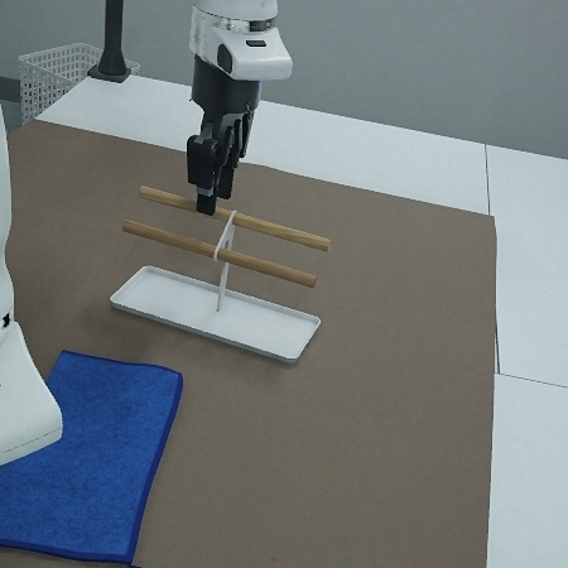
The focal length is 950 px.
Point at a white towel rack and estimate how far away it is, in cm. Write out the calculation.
Pixel: (226, 326)
Opposite edges: (202, 335), (239, 213)
Size in pixels = √((239 - 202)² + (335 - 213)²) = 127 px
Actual size ≈ 15.0 cm
Depth = focal length × actual size / size in pixels = 950 × 15.0 / 127 = 112.2 cm
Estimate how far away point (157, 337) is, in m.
1.125
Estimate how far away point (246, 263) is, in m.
1.085
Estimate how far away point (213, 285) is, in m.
1.218
